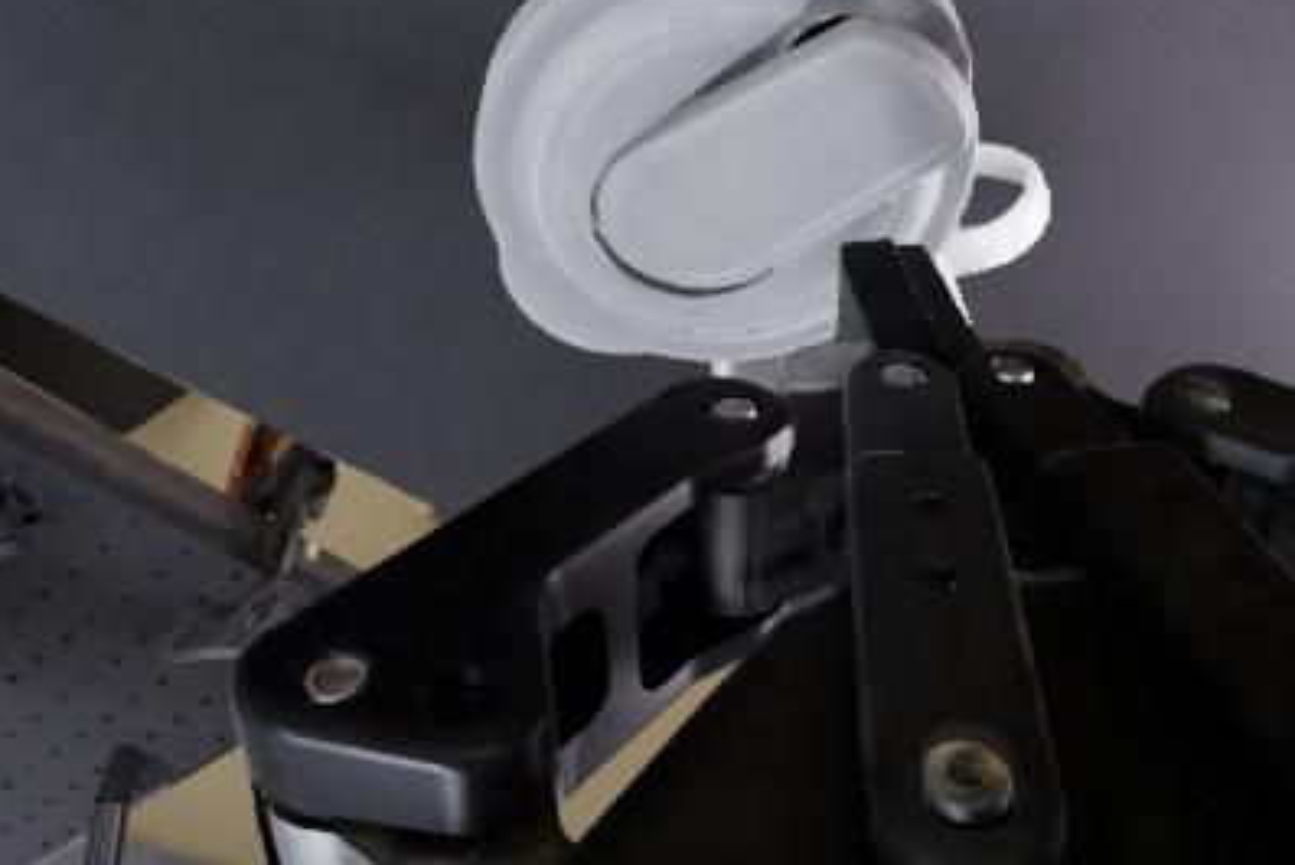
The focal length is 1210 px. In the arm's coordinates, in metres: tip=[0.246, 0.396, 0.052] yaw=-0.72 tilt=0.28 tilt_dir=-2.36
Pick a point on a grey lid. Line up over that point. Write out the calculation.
Grey lid: at (807, 99)
Spot straight below the gripper: (851, 176)
Gap right in the picture ≈ -0.008 m
Gap up in the picture ≈ 0.015 m
Picture right, in the arm's axes = (cos(yaw), sin(yaw)) = (cos(-0.72), sin(-0.72)) = (0.752, -0.659)
Picture up, in the arm's axes = (-sin(yaw), cos(yaw)) = (0.659, 0.752)
Move = gap right · picture right + gap up · picture up = -0.008 · (0.752, -0.659) + 0.015 · (0.659, 0.752) = (0.004, 0.017) m
New position = tip + move = (0.246, 0.396) + (0.004, 0.017) = (0.250, 0.413) m
Length of the move = √(0.004² + 0.017²) = 0.017 m
Lined up before moving (within 0.02 m)? 0.017 < 0.02, so yes
